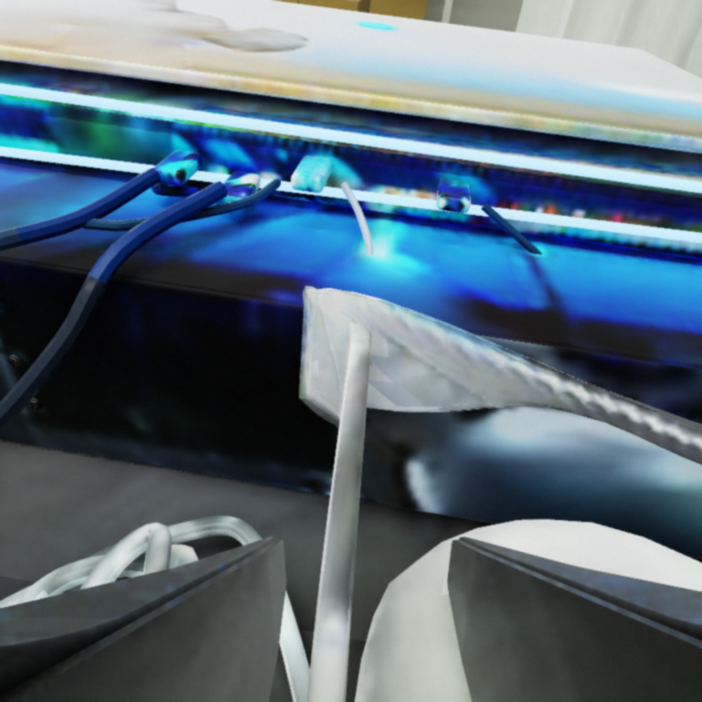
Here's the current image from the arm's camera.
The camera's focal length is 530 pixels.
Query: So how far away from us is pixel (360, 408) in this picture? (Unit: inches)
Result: 4.1 inches
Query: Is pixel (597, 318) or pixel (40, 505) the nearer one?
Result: pixel (597, 318)
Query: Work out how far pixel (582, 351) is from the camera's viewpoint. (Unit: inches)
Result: 6.4 inches
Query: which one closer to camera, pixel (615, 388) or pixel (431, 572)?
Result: pixel (431, 572)
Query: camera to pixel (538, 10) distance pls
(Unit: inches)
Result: 52.0 inches
